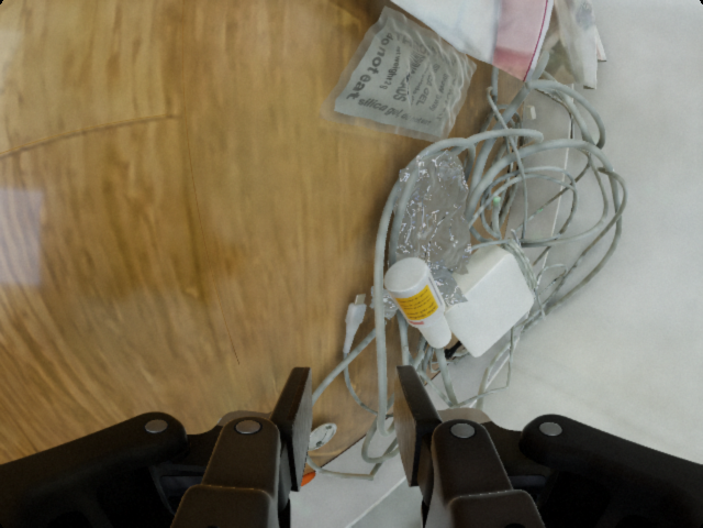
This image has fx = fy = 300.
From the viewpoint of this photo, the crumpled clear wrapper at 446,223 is 16.6 cm away.
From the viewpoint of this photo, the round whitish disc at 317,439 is 18.7 cm away.
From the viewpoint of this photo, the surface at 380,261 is 14.6 cm away.
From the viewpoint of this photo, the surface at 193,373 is 11.1 cm away.
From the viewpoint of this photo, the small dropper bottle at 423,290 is 15.1 cm away.
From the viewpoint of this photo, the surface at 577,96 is 12.3 cm away.
